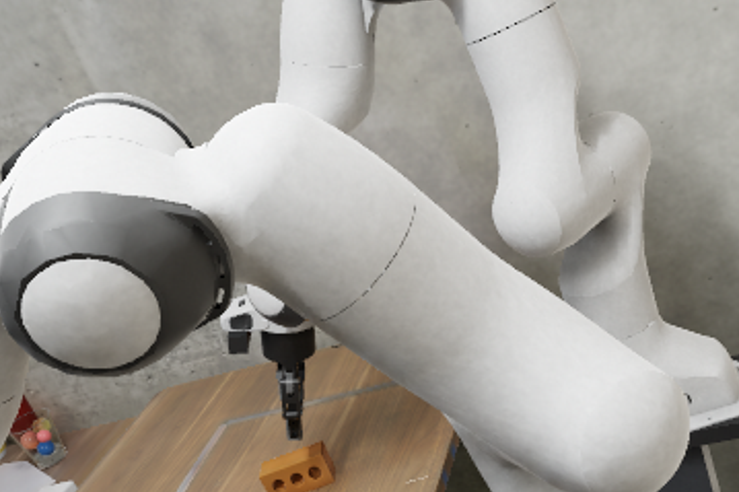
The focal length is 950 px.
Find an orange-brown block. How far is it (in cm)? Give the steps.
Location: (285, 486)
Edge pixels: (263, 485), (331, 460)
Size in pixels = sqrt((331 - 263)^2 + (485 - 460)^2) = 72 px
Physical size ≈ 10.6 cm
Depth = focal length * physical size / size in pixels = 950 * 10.6 / 72 = 139.9 cm
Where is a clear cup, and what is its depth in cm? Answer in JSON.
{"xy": [48, 453], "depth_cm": 197.3}
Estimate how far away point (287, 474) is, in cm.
141.4
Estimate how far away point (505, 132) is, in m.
1.08
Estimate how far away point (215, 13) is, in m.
1.61
